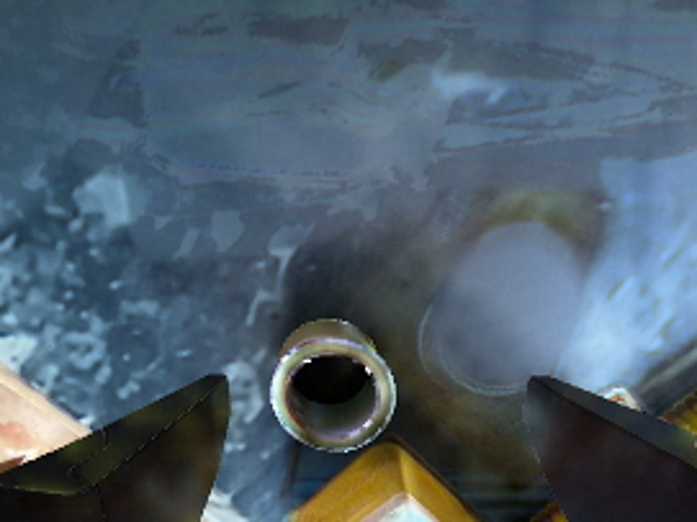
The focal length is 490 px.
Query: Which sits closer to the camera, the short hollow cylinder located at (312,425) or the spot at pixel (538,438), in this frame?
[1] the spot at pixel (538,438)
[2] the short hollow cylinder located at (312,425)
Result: 1
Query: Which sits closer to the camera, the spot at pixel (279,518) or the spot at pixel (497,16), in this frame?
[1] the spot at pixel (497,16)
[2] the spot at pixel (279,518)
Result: 1
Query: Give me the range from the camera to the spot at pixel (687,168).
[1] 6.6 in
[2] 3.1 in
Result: 1
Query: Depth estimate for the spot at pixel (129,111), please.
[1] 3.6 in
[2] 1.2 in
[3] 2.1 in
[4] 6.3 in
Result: 4
